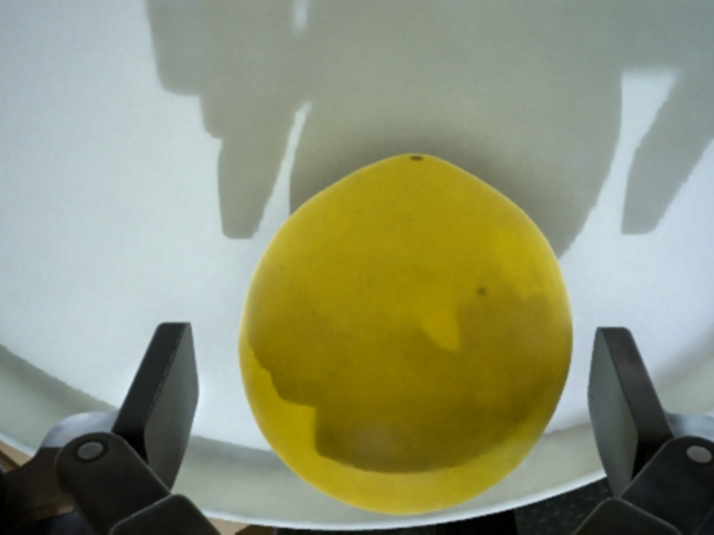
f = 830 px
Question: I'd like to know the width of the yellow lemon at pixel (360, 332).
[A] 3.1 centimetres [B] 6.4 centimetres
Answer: [B]

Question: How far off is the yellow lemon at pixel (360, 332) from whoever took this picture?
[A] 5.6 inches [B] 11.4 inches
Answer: [A]

